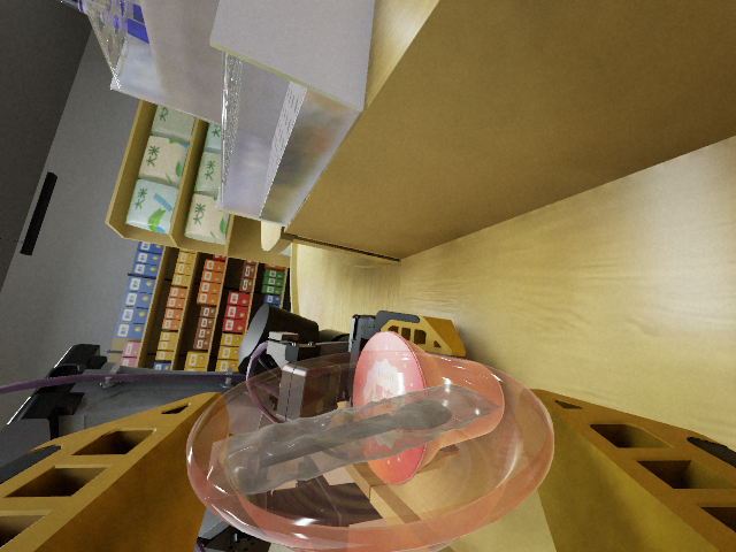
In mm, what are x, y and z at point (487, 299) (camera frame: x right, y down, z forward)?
(95, 19, 240)

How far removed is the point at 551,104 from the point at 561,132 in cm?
2.1

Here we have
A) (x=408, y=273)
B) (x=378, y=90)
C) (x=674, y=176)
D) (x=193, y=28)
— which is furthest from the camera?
(x=408, y=273)

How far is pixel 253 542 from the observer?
402 millimetres

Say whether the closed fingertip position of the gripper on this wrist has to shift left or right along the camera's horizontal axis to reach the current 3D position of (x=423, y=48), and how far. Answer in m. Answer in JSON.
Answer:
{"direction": "right", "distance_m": 0.018}

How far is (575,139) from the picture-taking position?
14.2 centimetres

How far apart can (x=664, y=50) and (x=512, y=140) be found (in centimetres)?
5.6

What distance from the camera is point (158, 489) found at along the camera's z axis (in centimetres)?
6.3

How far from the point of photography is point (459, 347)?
0.21m

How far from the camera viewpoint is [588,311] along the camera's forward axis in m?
0.17

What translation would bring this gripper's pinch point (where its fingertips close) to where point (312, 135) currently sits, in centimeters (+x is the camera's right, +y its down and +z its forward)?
(-3.1, -11.3, 6.7)

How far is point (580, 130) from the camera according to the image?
0.445 ft

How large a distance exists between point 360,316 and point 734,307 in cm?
21.0

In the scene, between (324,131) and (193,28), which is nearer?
(324,131)

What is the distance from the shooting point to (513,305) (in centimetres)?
21.7

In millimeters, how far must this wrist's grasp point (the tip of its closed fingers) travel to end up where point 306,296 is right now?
718

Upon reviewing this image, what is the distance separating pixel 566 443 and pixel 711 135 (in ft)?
0.52

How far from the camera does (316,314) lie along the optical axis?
67.3cm

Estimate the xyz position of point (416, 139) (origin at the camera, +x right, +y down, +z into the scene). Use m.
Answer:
(0.025, -0.069, 0.152)

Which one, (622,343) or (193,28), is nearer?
(622,343)

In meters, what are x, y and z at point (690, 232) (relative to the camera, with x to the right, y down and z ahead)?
(0.149, -0.020, 0.138)

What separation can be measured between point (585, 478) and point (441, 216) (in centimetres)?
19.9

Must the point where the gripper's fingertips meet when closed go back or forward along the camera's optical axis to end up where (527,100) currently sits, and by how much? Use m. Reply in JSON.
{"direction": "forward", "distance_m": 0.030}

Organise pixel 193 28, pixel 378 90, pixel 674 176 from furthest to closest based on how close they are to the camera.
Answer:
pixel 193 28
pixel 674 176
pixel 378 90

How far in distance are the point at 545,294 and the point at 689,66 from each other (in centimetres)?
12.6

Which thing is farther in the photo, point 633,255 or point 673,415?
point 633,255

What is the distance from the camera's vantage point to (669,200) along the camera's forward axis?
5.79 inches
